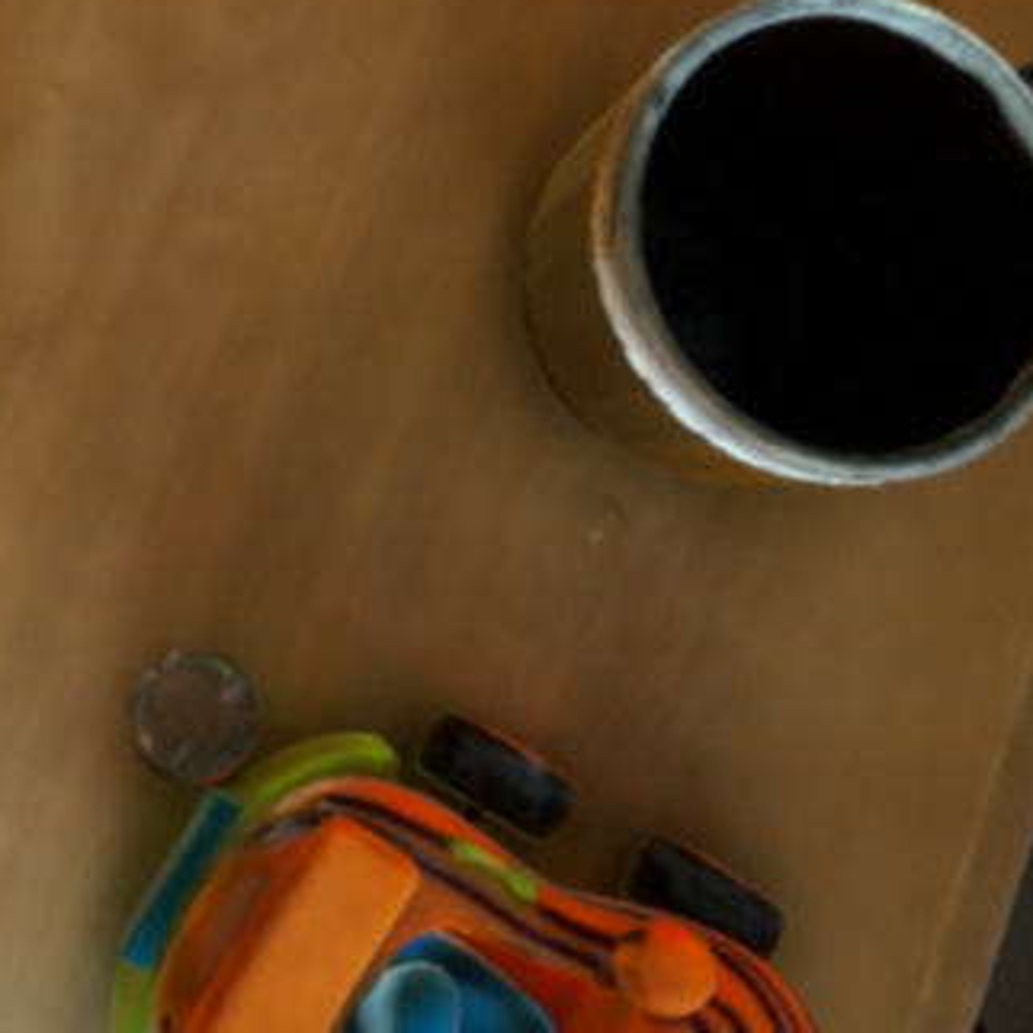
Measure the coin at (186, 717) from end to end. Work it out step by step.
Physical size ≈ 2.4 cm
Endpoints: (125, 717), (262, 717)
Apparent size = 262 − 125 = 137 px
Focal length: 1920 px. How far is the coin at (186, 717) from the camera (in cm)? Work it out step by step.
Distance = focal length × physical size ÷ apparent size = 1920 × 2.4 ÷ 137 = 33.6 cm
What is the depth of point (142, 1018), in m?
0.312
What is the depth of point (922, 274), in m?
0.333
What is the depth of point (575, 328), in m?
0.310
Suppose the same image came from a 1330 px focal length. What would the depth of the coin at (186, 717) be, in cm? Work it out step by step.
Distance = focal length × physical size ÷ apparent size = 1330 × 2.4 ÷ 137 = 23.3 cm
